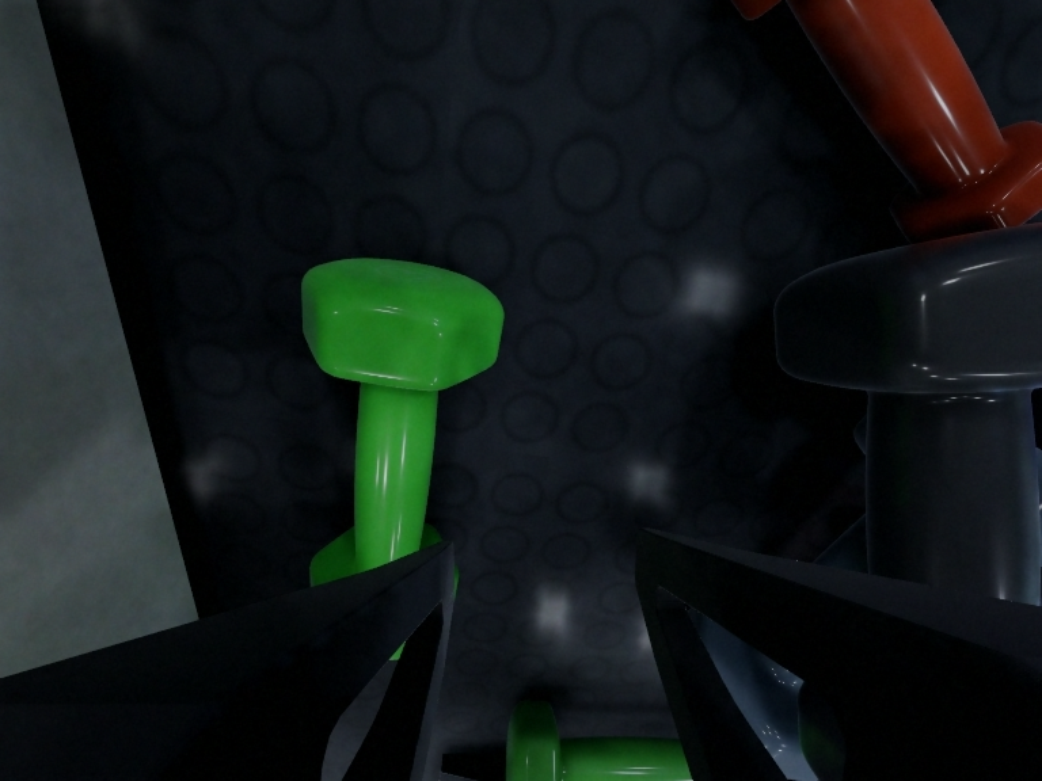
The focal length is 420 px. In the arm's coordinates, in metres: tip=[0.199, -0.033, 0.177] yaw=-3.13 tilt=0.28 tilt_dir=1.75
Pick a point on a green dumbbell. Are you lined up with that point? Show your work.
Green dumbbell: at (433, 335)
Where the gripper would land: (522, 385)
Gap right in the image ~ -0.027 m
Gap up in the image ~ 0.043 m
Image right, in the arm's axes = (cos(yaw), sin(yaw)) = (cos(-3.13), sin(-3.13)) = (-1.000, -0.012)
Image up, in the arm's axes = (-sin(yaw), cos(yaw)) = (0.012, -1.000)
Move = gap right * image right + gap up * image up = -0.027 * (-1.000, -0.012) + 0.043 * (0.012, -1.000) = (0.028, -0.043) m
New position = tip + move = (0.199, -0.033) + (0.028, -0.043) = (0.227, -0.076) m
Distance to move = sqrt(0.028**2 + (-0.043)**2) = 0.051 m
Lined up (within 0.02 m)? 0.051 >= 0.02, so no
